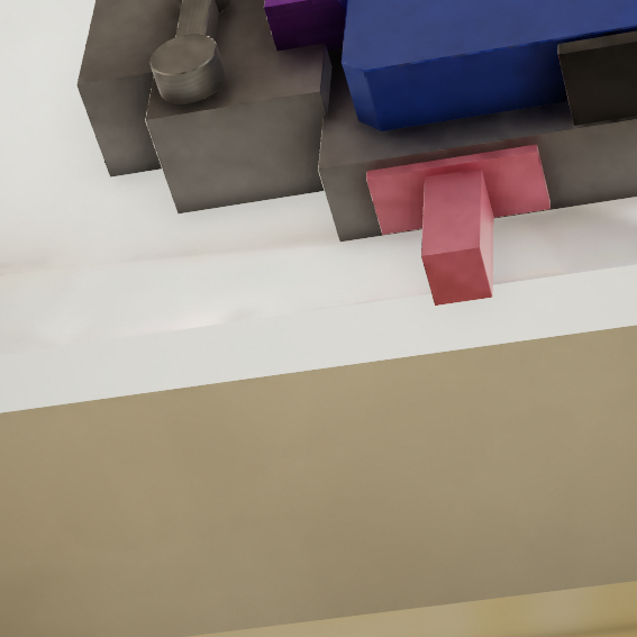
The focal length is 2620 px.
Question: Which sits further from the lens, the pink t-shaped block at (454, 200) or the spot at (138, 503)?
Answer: The spot at (138, 503), by depth.

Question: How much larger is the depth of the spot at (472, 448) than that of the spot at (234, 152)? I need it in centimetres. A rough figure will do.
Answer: It's 82 cm deeper.

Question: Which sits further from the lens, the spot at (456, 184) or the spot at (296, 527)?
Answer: The more distant is the spot at (296, 527).

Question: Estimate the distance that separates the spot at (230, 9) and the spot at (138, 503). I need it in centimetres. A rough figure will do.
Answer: It comes to 87 cm.

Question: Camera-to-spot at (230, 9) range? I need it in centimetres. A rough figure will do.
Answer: Roughly 59 cm.

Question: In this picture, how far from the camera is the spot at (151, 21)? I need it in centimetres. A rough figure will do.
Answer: The camera is 59 cm from the spot at (151, 21).

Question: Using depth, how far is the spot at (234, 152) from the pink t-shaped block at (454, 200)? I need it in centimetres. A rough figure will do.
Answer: approx 6 cm

